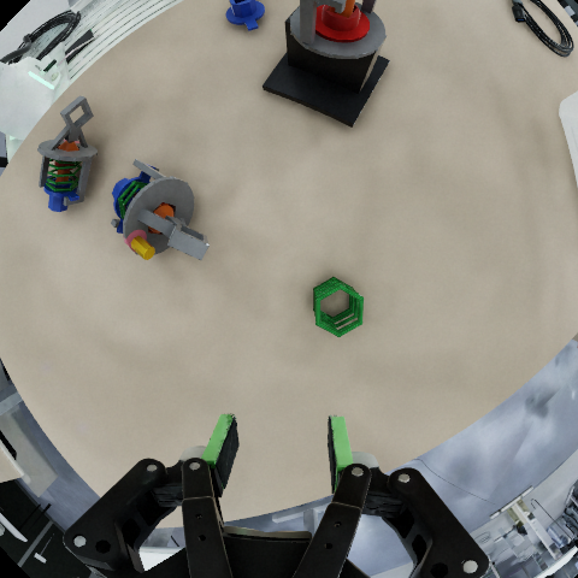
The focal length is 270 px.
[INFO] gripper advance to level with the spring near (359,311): 5.2cm
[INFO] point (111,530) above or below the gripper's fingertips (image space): below
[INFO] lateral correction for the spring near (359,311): 5.0cm right
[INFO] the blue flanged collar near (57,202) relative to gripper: 22.8cm left, 15.3cm up, 7.0cm forward
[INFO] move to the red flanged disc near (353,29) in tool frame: 4.4cm right, 24.4cm up, 2.0cm forward
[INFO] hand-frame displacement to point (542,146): 28.3cm right, 22.7cm up, 9.5cm forward
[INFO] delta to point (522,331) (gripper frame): 25.2cm right, 1.5cm up, 9.3cm forward
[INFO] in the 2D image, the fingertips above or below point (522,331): below
